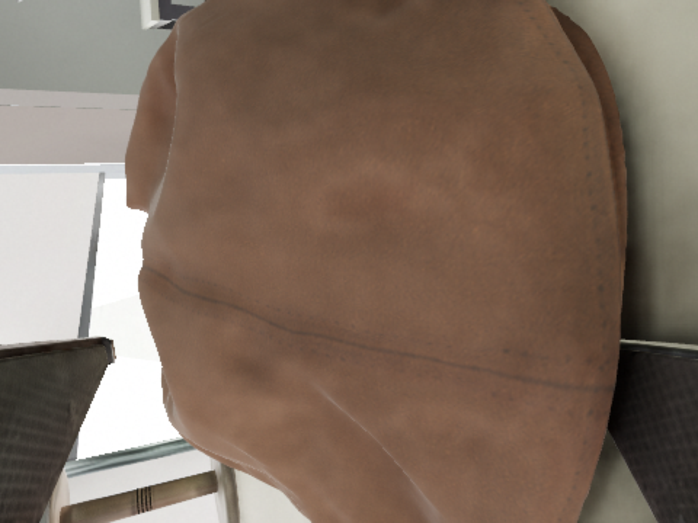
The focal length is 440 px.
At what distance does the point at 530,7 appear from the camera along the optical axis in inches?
2.71

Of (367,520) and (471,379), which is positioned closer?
(471,379)

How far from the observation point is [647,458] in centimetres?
6.4

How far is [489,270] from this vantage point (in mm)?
67

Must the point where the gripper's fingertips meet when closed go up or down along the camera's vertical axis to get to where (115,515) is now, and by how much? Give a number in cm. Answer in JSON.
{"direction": "down", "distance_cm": 29.3}

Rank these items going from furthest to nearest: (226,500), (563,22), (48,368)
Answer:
(226,500)
(563,22)
(48,368)

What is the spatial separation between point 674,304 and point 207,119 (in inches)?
3.61

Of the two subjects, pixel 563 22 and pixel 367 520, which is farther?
pixel 367 520

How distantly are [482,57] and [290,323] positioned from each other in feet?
0.193

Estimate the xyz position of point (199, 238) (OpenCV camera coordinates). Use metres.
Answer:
(-0.036, -0.005, 0.102)

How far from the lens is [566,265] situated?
0.063 metres

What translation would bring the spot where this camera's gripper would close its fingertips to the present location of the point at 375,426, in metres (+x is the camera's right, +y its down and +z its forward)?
(0.005, 0.016, 0.005)

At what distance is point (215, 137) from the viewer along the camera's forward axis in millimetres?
93

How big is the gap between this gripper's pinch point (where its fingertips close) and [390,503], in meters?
0.057

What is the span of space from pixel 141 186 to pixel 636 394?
0.185 metres

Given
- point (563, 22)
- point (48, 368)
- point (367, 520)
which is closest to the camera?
point (48, 368)

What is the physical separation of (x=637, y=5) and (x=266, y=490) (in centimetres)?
38.5

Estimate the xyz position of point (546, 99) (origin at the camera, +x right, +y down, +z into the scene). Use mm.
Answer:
(27, -22, 63)

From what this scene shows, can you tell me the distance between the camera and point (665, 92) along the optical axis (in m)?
0.070

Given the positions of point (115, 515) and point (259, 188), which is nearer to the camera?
point (259, 188)

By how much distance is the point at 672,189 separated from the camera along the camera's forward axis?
0.070 metres

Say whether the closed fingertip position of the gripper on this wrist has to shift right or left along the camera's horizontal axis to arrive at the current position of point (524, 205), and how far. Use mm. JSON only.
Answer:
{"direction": "right", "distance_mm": 25}

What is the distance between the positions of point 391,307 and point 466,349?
1.4 cm

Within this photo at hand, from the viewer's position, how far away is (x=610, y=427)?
2.85 inches

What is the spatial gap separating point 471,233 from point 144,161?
0.519 ft

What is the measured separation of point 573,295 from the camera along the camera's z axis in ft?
0.203

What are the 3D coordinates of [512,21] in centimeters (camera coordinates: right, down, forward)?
(2.4, -3.6, 6.7)
